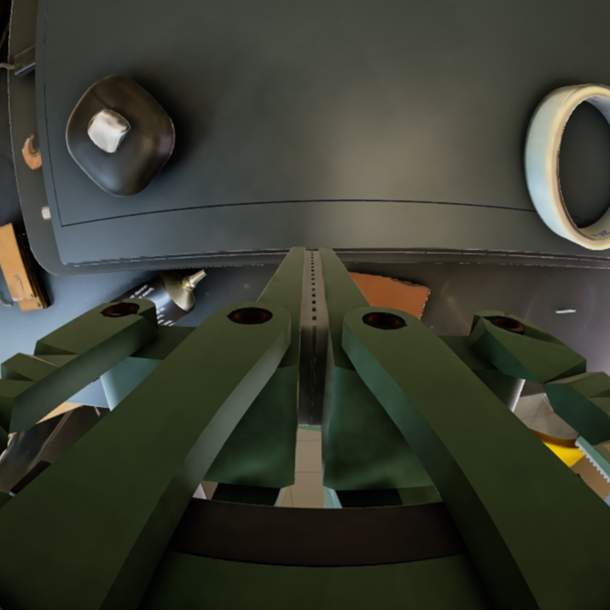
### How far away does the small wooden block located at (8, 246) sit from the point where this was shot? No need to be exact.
8 in

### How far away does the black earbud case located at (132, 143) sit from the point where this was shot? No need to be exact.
5 in

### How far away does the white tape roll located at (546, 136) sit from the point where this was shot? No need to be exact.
4 in

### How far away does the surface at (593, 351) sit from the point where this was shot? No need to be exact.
10 in

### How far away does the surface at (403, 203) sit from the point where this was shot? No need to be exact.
6 in

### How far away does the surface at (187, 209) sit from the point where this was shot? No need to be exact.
6 in

